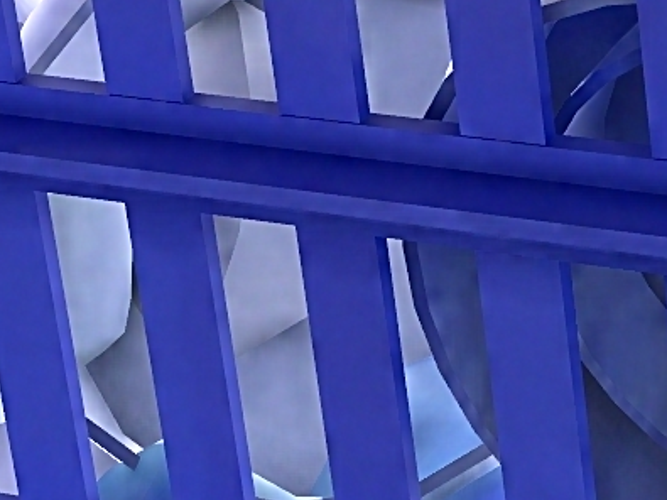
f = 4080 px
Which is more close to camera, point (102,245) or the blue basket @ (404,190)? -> blue basket @ (404,190)
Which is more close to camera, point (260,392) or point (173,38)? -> point (173,38)
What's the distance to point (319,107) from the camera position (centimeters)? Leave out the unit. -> 56.1
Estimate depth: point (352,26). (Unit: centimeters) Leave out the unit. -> 55.4
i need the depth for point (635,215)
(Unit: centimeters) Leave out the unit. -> 53.3
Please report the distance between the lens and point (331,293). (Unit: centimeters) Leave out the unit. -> 57.4
